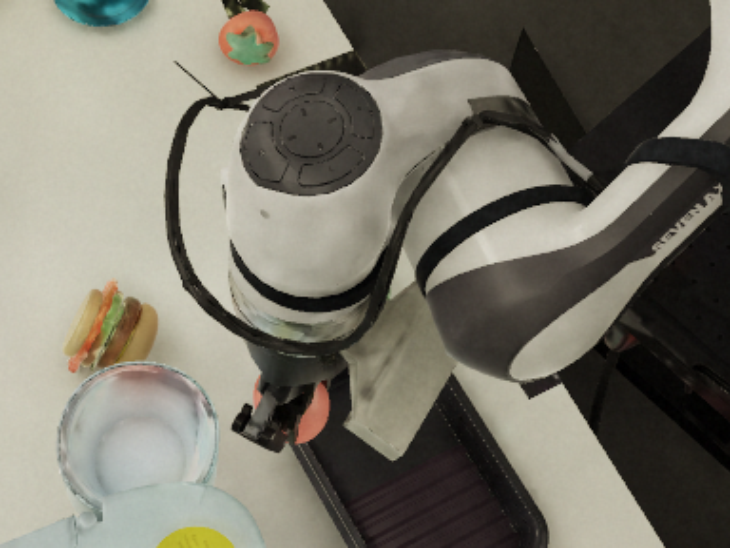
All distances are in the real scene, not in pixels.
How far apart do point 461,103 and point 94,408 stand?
42.5 centimetres

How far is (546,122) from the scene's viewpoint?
7.384ft

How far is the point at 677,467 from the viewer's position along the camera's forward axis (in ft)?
6.849

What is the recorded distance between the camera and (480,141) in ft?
2.479

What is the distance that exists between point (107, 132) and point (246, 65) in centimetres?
15.1

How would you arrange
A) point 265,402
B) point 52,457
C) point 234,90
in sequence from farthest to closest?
point 234,90
point 52,457
point 265,402

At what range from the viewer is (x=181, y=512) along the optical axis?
99.1 cm

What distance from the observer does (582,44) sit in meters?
2.411

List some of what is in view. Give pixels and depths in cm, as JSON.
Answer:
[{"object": "toy strawberry", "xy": [244, 44], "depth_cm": 137.6}, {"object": "toy hamburger", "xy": [101, 326], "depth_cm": 119.4}]

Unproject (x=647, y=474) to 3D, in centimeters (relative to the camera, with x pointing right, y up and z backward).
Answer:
(39.6, -28.2, -207.8)

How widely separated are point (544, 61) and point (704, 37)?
3.059 feet

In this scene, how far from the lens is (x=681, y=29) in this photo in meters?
2.443

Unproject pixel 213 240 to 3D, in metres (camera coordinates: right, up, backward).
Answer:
(-0.136, 0.030, -1.322)

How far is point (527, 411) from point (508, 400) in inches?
0.75

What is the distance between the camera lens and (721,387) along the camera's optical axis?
128.0cm

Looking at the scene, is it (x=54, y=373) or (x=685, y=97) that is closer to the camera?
(x=54, y=373)

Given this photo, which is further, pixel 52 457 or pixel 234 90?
pixel 234 90

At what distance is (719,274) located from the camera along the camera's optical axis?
1331 millimetres
